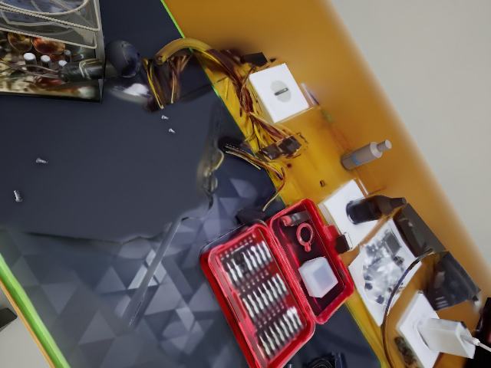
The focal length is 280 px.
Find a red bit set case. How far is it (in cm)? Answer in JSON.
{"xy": [248, 303], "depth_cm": 34.7}
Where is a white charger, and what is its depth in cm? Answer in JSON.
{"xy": [439, 336], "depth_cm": 44.7}
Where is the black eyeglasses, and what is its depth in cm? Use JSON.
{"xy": [321, 363], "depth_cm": 37.2}
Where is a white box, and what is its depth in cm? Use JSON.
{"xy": [406, 320], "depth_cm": 47.6}
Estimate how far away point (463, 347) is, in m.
0.425
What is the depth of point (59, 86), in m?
0.313
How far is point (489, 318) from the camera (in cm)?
60.8
